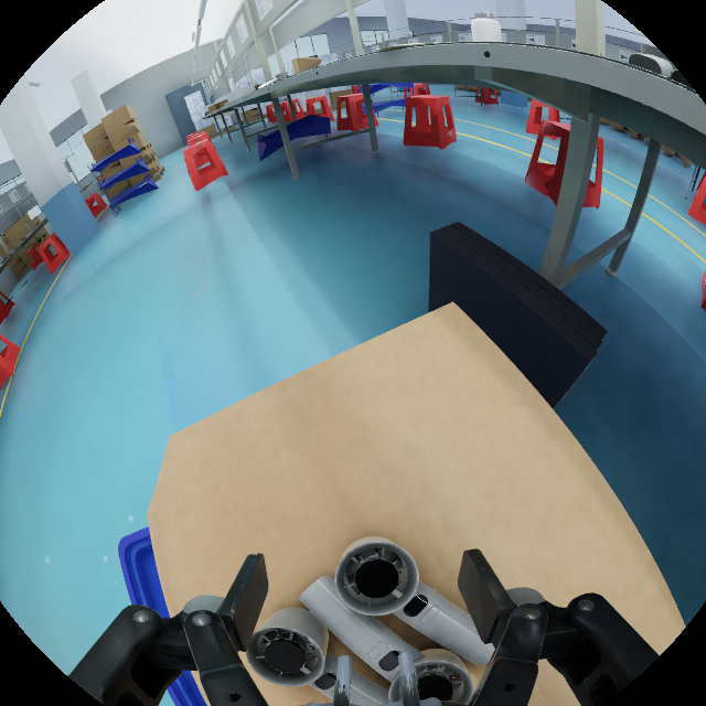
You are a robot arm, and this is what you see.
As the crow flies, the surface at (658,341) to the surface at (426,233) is 42.1 inches.
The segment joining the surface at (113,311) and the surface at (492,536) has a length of 76.5 inches.
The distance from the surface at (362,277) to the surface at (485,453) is 35.6 inches.
